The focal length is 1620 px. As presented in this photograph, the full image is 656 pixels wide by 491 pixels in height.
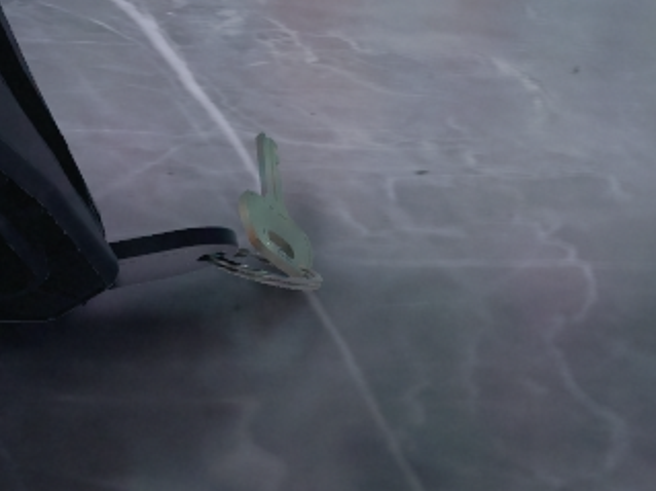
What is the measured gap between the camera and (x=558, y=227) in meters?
0.282

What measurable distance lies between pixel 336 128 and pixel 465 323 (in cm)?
7.7

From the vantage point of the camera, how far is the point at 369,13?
14.85 inches

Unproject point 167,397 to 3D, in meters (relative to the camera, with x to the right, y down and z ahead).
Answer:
(-0.023, 0.022, 0.234)

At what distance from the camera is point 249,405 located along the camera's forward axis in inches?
9.13

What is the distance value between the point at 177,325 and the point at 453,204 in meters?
0.063

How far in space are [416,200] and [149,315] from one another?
0.197 ft

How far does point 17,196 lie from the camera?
0.675ft

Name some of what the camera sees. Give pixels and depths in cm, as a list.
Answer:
- black key tag [266,218]: 26.4 cm

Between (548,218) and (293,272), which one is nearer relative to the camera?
(293,272)

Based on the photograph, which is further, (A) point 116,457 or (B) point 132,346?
(B) point 132,346

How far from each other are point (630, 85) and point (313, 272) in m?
0.112

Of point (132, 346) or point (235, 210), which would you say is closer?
point (132, 346)

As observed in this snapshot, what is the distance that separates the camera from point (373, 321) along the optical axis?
9.96 inches

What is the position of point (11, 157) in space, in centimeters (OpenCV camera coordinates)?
(-3.6, -1.0, 18.6)

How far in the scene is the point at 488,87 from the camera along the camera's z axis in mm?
338

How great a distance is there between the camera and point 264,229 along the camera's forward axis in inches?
10.26

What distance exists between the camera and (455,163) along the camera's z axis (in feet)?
1.000
